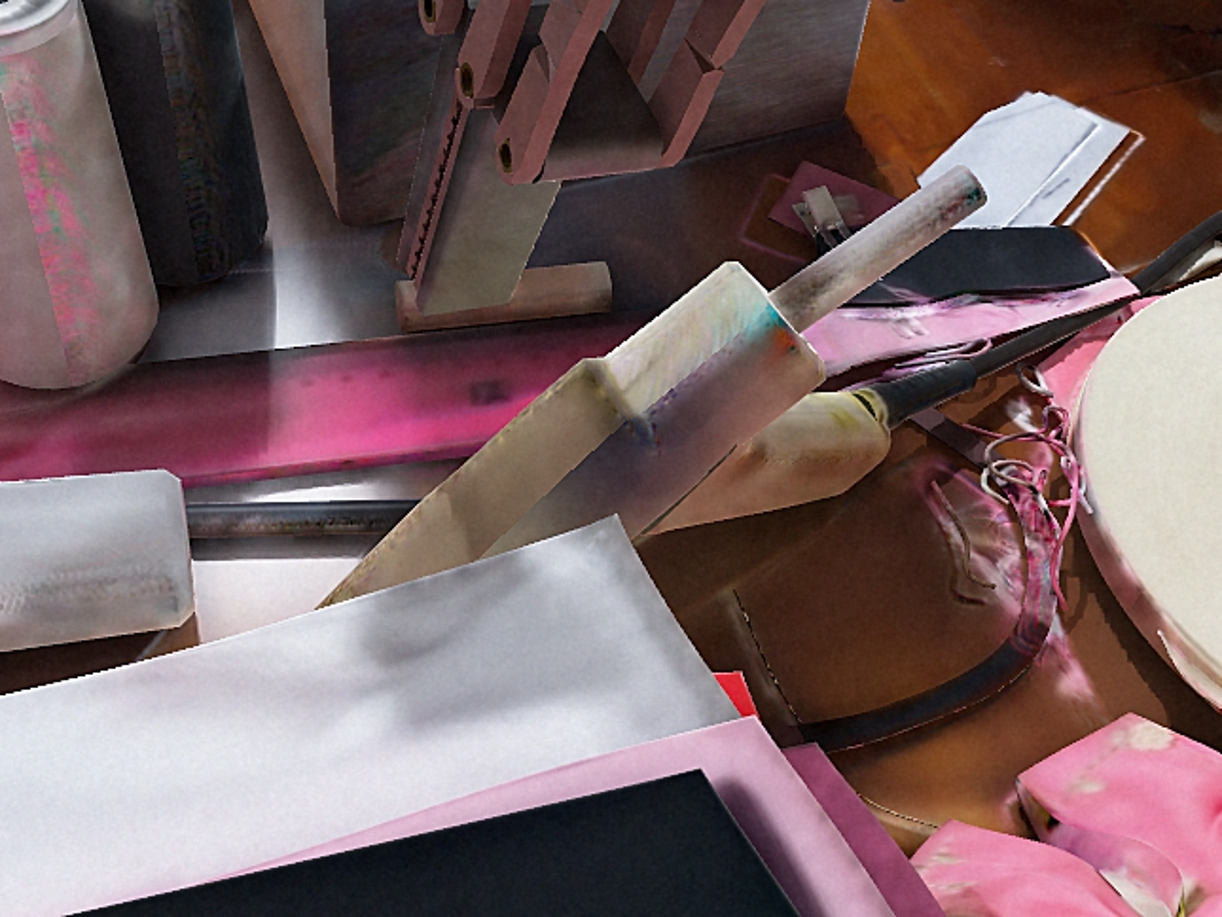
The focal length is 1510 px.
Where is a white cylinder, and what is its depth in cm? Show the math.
Location: (53, 580)
Endpoints: (34, 479), (52, 644)
Apparent size = √((52 − 34)² + (644 − 479)²) = 166 px
Physical size ≈ 3.7 cm
Distance = focal length × physical size ÷ apparent size = 1510 × 3.7 ÷ 166 = 33.7 cm
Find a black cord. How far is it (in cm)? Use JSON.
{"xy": [1181, 245], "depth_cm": 45.0}
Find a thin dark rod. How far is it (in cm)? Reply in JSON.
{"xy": [317, 521], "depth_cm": 37.1}
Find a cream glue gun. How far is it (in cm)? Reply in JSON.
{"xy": [718, 429], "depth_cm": 30.2}
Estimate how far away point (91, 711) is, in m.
0.22
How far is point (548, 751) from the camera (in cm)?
21.0
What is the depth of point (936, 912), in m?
0.20
